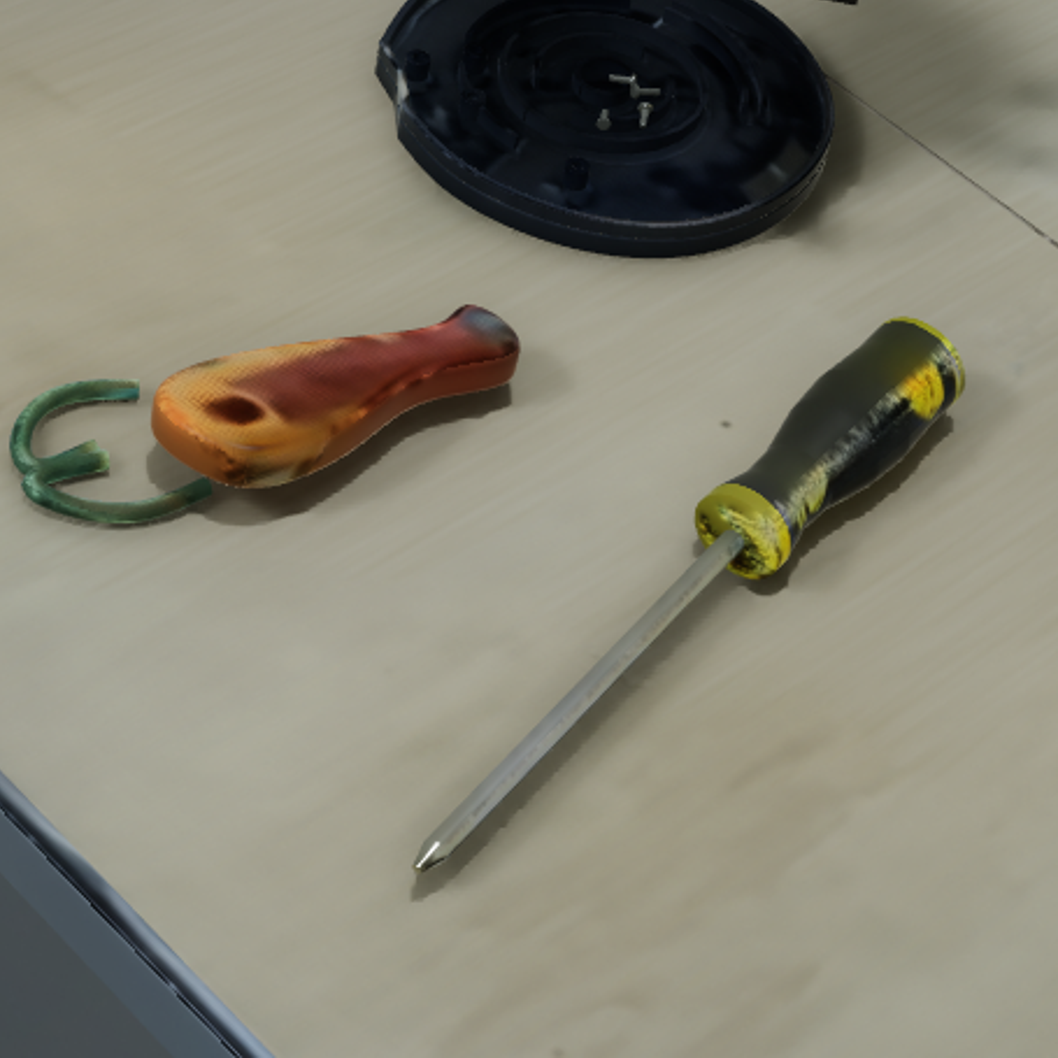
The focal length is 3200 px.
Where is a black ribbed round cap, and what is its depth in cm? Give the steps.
Pixel: (524, 117)
Edge pixels: (377, 53), (827, 153)
Span in pixels = sqrt((827 - 377)^2 + (153 - 53)^2) = 461 px
Actual span ≈ 14.7 cm
Distance = focal length * actual span / span in pixels = 3200 * 14.7 / 461 = 102.0 cm
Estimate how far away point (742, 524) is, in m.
0.876
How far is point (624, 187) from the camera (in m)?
0.995
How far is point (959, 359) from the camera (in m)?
0.934
